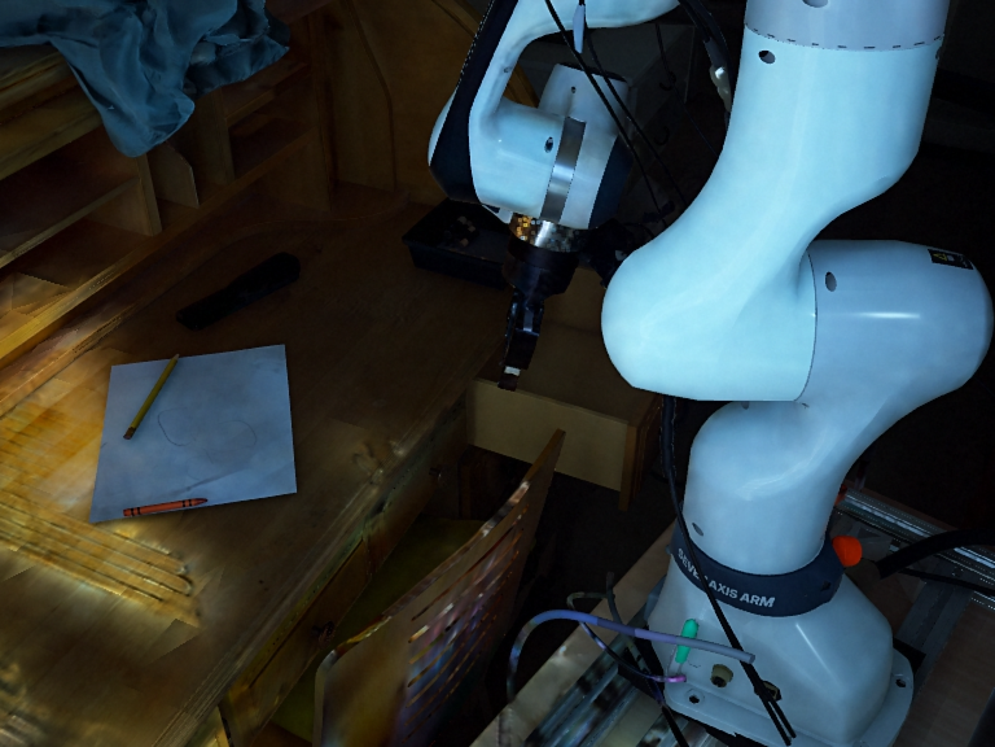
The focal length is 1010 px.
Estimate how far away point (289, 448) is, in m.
1.146
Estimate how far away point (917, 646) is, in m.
0.907
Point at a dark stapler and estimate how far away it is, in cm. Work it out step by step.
Pixel: (253, 288)
Endpoints: (180, 322), (299, 260)
Size in pixels = √((299 - 180)² + (322 - 260)²) = 134 px
Physical size ≈ 18.8 cm
Distance from the camera = focal length · physical size / size in pixels = 1010 · 18.8 / 134 = 141.7 cm
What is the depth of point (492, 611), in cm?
120.3
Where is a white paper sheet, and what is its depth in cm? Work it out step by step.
Pixel: (196, 419)
Endpoints: (101, 444), (291, 420)
Size in pixels = √((291 - 101)² + (444 - 420)²) = 192 px
Physical size ≈ 21.5 cm
Distance from the camera = focal length · physical size / size in pixels = 1010 · 21.5 / 192 = 113.1 cm
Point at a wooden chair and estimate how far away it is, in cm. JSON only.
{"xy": [419, 642], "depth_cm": 99.8}
